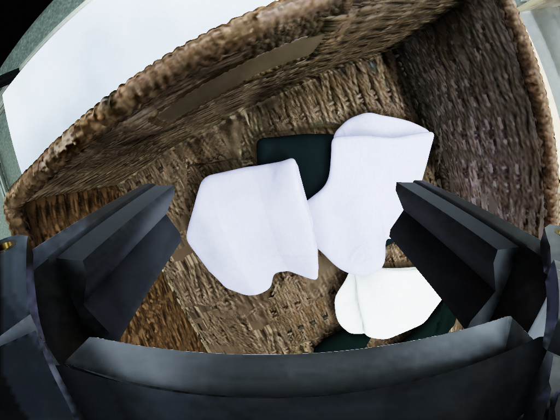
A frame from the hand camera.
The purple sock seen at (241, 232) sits 175 mm from the camera.
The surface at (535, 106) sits 82 mm from the camera.
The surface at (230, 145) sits 193 mm from the camera.
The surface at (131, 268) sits 64 mm from the camera.
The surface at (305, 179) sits 179 mm from the camera.
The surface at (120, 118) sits 80 mm from the camera.
